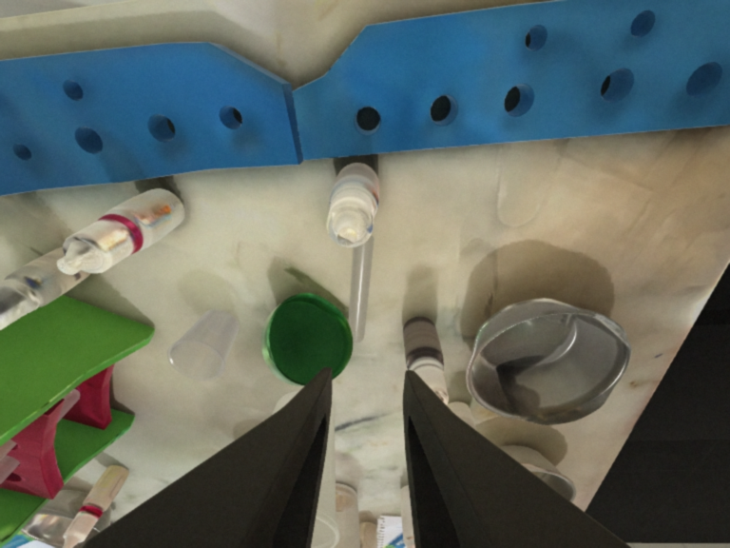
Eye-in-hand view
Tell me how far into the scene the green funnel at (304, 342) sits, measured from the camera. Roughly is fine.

21 centimeters

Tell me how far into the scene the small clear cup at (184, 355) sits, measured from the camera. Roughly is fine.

20 centimeters

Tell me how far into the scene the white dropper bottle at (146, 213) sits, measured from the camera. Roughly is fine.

15 centimeters

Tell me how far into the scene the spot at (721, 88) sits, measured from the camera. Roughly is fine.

12 centimeters

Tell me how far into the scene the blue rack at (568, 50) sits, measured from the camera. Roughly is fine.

12 centimeters

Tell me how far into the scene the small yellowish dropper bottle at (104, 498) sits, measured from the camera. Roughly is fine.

30 centimeters

